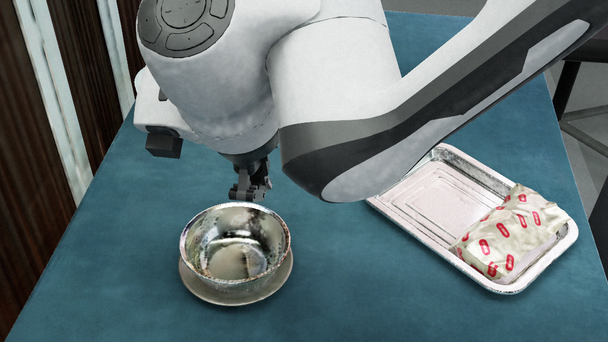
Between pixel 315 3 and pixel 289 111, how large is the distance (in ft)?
0.25

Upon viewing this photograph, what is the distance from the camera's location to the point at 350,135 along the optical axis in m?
0.41

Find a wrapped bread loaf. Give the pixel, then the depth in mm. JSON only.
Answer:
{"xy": [513, 232], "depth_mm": 771}

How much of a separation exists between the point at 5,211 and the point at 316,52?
0.58 metres

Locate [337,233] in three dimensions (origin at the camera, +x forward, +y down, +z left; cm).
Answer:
(82.9, 8.0, -4.3)

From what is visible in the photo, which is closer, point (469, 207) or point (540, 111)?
point (469, 207)

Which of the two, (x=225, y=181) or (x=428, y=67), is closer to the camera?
(x=428, y=67)

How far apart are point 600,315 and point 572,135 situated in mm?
1474

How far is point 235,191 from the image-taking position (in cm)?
63.8

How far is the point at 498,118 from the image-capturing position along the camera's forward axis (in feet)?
3.37

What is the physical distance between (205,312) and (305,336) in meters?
0.12

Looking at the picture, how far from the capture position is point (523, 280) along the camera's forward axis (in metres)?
0.75

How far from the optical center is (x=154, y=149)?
0.58 m

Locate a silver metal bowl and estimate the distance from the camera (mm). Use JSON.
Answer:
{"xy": [224, 258], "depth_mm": 788}

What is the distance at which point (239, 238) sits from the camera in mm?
810

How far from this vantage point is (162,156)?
23.74 inches

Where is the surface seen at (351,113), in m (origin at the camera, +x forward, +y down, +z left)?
(0.414, -0.037, -0.031)

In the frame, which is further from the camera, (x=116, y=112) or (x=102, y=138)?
(x=116, y=112)

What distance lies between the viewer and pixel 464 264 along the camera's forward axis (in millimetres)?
766
